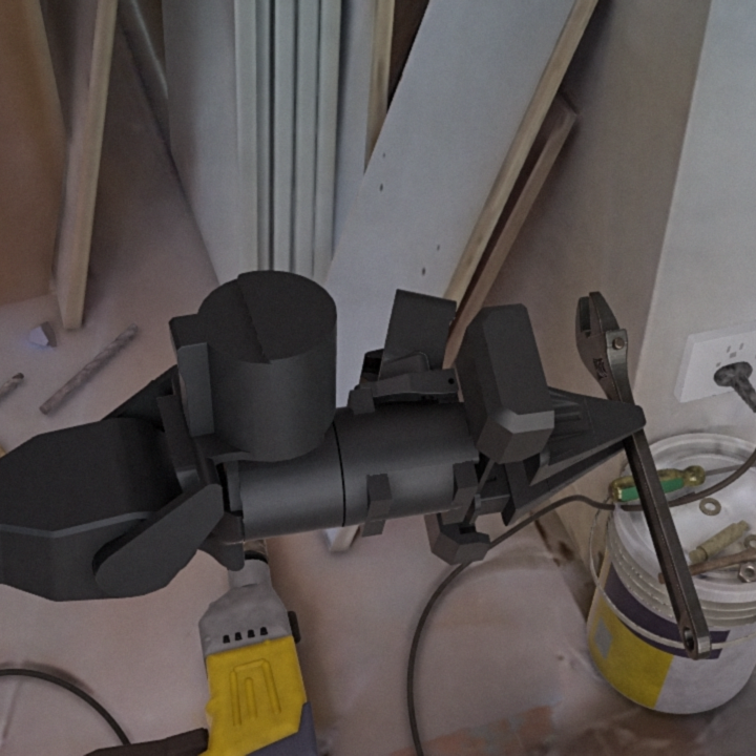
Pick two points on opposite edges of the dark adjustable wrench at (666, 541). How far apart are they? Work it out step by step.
Actual size ≈ 11.6 cm
Edge pixels: (634, 432), (702, 659)
Apparent size = sqrt((702 - 634)^2 + (659 - 432)^2) = 237 px
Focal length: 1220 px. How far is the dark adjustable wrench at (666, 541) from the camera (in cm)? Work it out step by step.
Distance from the camera = focal length * actual size / apparent size = 1220 * 11.6 / 237 = 59.7 cm
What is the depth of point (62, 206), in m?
1.442
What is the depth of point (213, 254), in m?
1.543
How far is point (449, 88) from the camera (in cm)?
107.9
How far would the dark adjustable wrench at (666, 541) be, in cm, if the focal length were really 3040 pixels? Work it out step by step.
Distance from the camera = focal length * actual size / apparent size = 3040 * 11.6 / 237 = 148.8 cm
